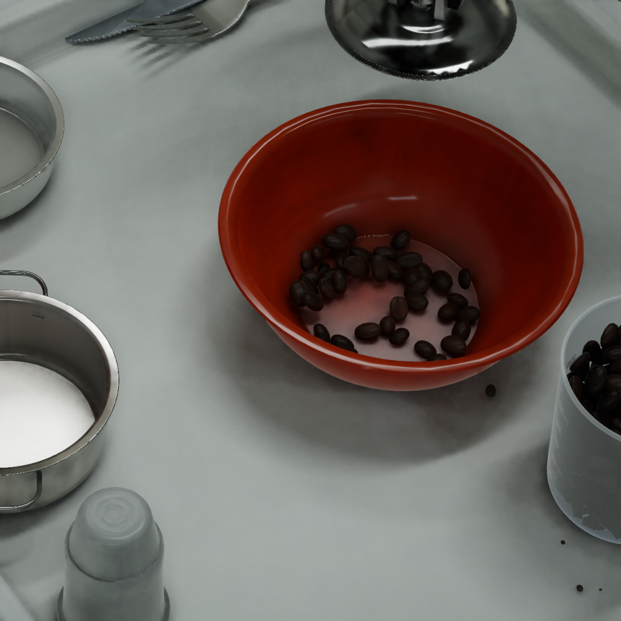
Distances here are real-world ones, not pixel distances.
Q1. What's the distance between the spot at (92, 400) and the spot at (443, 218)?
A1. 7.6 inches

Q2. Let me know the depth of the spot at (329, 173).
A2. 38.5 inches

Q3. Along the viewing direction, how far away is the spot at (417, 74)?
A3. 38.6 inches

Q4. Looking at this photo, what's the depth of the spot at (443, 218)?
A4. 38.9 inches

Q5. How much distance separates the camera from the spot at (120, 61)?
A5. 41.5 inches

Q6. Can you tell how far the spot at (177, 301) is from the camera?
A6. 37.7 inches

